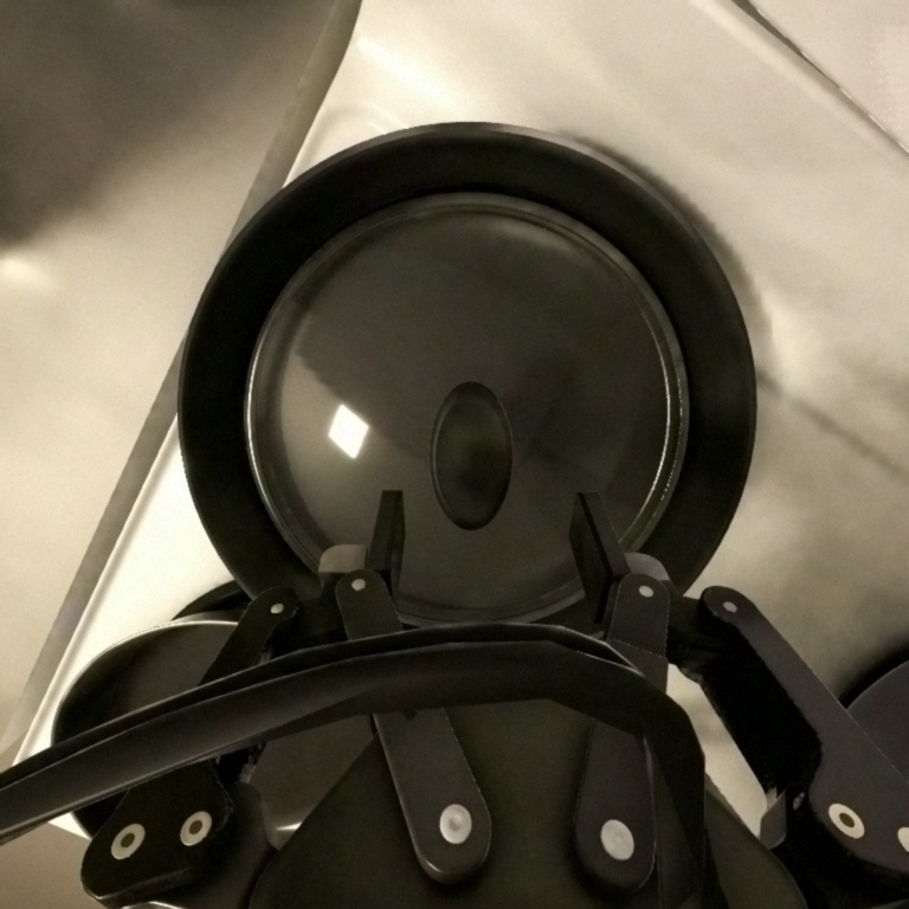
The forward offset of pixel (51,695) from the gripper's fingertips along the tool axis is 4 cm.
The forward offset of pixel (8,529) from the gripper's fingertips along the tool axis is 8 cm.
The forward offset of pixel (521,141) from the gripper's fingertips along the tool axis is 10 cm.
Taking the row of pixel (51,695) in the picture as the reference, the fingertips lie above it.
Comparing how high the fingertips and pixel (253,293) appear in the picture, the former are lower.
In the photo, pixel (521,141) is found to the right of the gripper.
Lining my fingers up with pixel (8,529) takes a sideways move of 28 cm to the left.
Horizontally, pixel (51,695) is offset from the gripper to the left.
